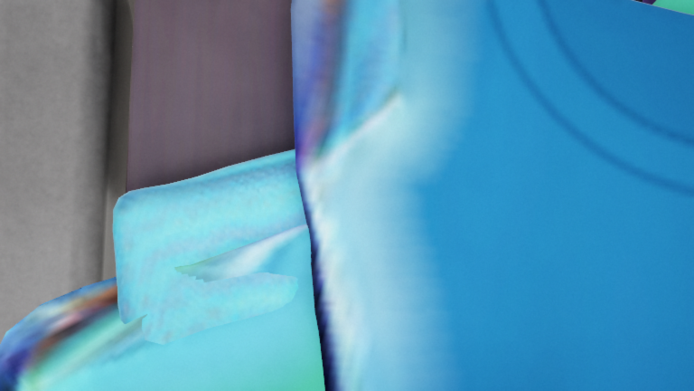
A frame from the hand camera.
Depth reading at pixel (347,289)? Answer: 221 millimetres
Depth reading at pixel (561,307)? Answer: 228 millimetres
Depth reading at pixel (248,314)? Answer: 225 millimetres
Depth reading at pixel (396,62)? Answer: 229 millimetres
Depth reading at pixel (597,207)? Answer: 233 millimetres
